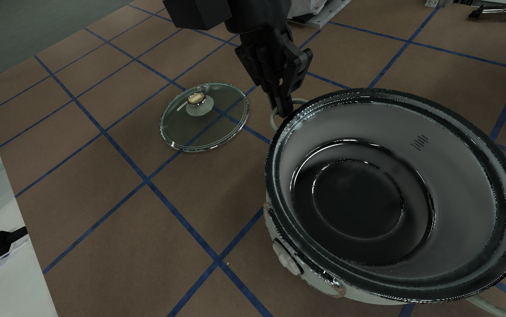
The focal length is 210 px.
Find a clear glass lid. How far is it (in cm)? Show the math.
Location: (227, 104)
Opposite edges: (162, 138), (246, 96)
Apparent size = √((246 - 162)² + (138 - 96)²) = 94 px
Actual size ≈ 23.7 cm
Distance from the camera = focal length · actual size / apparent size = 210 · 23.7 / 94 = 52.9 cm
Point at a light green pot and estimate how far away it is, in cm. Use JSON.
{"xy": [383, 159], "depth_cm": 31.1}
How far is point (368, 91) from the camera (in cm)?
27.2
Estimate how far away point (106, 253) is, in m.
0.390
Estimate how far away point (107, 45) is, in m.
0.845
